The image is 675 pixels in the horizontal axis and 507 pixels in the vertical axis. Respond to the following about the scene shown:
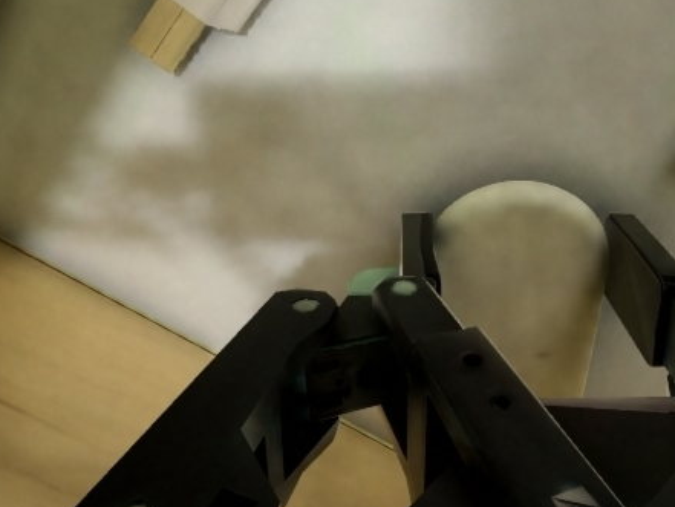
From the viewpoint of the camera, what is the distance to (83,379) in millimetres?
175

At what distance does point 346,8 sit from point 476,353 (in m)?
0.088

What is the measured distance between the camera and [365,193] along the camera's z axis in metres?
0.168

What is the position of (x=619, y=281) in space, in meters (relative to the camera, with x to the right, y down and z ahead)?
(0.069, 0.006, 0.149)

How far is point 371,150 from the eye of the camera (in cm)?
16.1

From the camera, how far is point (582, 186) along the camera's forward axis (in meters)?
0.159

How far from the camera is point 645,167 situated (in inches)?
6.05

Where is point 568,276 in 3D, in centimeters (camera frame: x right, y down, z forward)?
(6.0, 0.5, 15.7)

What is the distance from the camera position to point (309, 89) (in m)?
0.154

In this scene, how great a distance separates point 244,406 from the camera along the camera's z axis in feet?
0.307

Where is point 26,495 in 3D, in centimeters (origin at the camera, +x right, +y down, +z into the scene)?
(-6.4, 4.9, 15.0)

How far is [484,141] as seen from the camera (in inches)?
6.12

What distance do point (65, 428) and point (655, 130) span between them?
6.30 inches

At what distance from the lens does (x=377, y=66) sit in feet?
0.486
